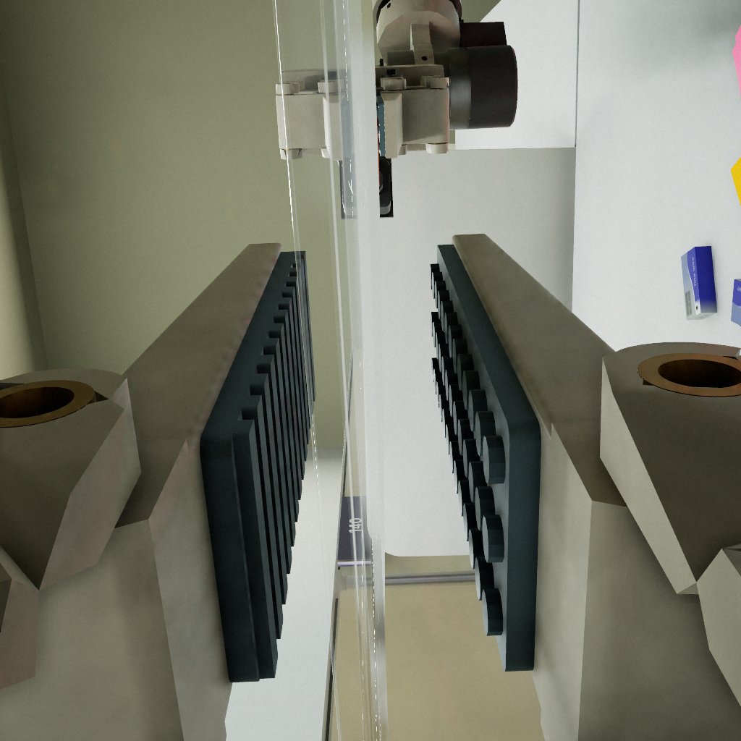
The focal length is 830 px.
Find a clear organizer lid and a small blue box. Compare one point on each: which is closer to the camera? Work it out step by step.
Clear organizer lid: pixel (341, 413), depth ≈ 9.0 cm
Small blue box: pixel (699, 278), depth ≈ 61.7 cm
Comparison: 9.0 < 61.7
Closer: clear organizer lid
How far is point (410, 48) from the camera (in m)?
0.622
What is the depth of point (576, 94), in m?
1.011
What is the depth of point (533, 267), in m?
1.044
